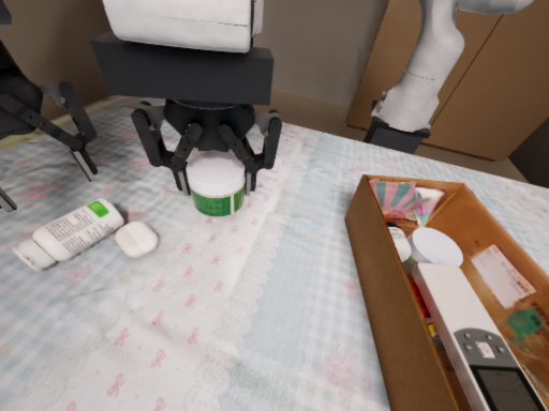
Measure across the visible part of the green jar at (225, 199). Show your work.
Real size ≈ 6.1 cm
Opposite edges: (193, 200), (244, 199)
Size in the image = sqrt((244 - 193)^2 + (200 - 199)^2) = 51 px
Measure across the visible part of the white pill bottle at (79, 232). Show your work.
Real size ≈ 4.9 cm
Opposite edges: (69, 212), (87, 247)
Size in the image = sqrt((87 - 69)^2 + (247 - 212)^2) = 39 px
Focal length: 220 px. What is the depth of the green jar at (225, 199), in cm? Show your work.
Depth = focal length * real size / size in the image = 220 * 6.1 / 51 = 26.3 cm
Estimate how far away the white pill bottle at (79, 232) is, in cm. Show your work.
Depth = focal length * real size / size in the image = 220 * 4.9 / 39 = 27.6 cm
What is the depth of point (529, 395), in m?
0.18
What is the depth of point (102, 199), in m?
0.30
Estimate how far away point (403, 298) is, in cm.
20.9
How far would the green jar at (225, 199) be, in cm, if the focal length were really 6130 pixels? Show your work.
Depth = focal length * real size / size in the image = 6130 * 6.1 / 51 = 733.2 cm
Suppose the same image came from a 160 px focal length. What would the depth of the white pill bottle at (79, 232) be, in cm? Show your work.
Depth = focal length * real size / size in the image = 160 * 4.9 / 39 = 20.1 cm
